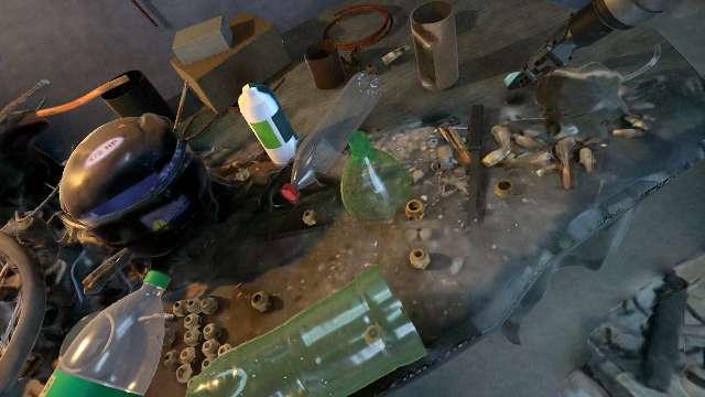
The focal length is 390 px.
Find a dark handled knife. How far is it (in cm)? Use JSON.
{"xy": [474, 128], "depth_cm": 61.8}
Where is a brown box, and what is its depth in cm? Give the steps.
Location: (239, 66)
Edge pixels: (191, 90), (276, 27)
Apparent size = √((276 - 191)² + (90 - 27)²) = 106 px
True size ≈ 23.0 cm
Depth = focal length × true size / apparent size = 390 × 23.0 / 106 = 84.6 cm
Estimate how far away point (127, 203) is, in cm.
51.2
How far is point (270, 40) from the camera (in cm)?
84.6
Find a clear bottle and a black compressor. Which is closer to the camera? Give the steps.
Clear bottle: at (114, 369), depth ≈ 44.0 cm
Black compressor: at (120, 216), depth ≈ 51.5 cm
Depths: 44.0 < 51.5
Answer: clear bottle
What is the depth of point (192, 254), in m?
0.62
